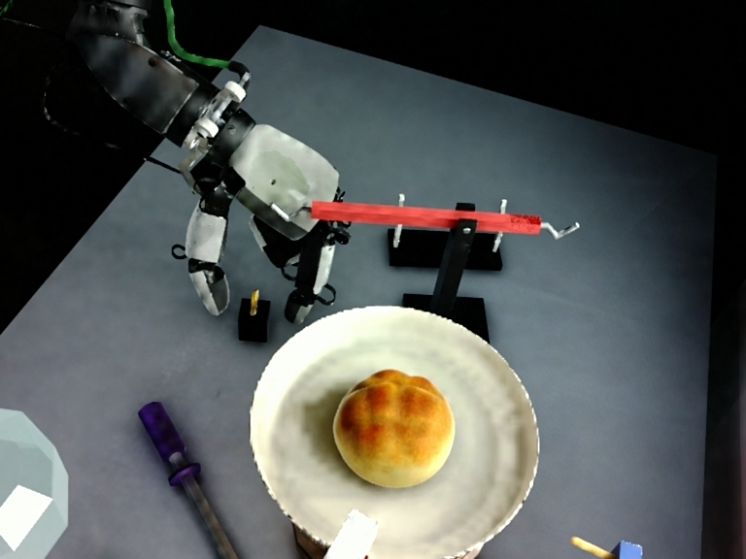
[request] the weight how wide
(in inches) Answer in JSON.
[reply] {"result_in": 1.0}
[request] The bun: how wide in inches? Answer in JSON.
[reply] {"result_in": 3.1}
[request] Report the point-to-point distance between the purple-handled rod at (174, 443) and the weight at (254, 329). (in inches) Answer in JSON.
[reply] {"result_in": 5.0}
